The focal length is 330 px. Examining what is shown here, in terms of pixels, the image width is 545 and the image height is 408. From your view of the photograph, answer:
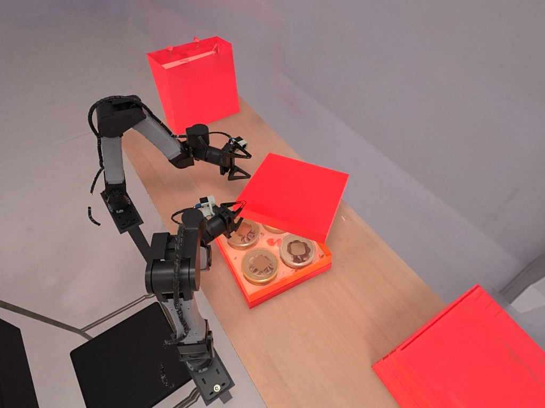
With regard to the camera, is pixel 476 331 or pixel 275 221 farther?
pixel 275 221

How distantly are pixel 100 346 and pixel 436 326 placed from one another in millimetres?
1145

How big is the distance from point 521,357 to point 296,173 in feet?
2.437

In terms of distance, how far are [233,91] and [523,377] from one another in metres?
1.331

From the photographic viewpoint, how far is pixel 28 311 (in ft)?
3.437

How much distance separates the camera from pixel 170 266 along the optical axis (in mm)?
610

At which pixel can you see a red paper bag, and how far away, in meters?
[209,76], 1.310 meters

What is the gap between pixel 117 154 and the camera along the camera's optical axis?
3.245ft

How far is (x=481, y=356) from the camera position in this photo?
2.358 ft

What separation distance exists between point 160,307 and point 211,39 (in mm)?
1096

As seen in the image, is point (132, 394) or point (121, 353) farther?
point (121, 353)

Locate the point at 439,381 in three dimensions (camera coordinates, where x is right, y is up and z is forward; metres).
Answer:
(0.349, -0.371, 0.688)

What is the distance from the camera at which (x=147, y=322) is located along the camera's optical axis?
1282mm

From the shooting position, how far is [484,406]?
2.173ft

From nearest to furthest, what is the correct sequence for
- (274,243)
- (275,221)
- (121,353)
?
(275,221), (274,243), (121,353)

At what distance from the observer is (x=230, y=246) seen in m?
1.042

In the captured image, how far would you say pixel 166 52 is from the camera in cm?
125.9

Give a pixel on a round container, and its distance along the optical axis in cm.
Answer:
(261, 265), 97.1 cm

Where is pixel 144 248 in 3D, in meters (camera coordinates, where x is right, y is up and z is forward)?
(-0.541, -0.188, 1.390)
